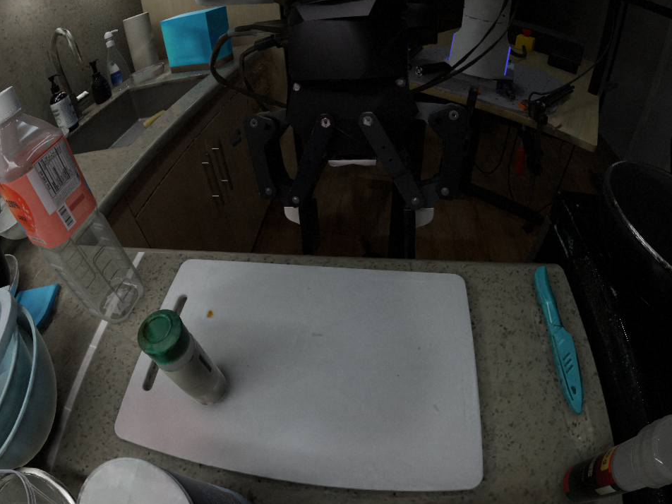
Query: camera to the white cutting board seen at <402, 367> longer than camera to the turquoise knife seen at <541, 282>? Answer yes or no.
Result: no
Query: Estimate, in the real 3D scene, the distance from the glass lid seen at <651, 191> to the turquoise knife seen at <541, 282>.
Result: Straight line: 19.0 cm.
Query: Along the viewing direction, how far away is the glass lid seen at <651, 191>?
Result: Close to 29.5 cm.
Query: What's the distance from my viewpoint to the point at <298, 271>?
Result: That's 42.0 cm.
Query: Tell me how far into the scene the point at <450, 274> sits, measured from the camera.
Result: Roughly 40.2 cm.
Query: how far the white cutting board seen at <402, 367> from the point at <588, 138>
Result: About 63.3 cm apart.
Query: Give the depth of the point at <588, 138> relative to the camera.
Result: Around 57.1 cm.
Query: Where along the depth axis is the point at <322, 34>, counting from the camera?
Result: Roughly 15.8 cm from the viewpoint.
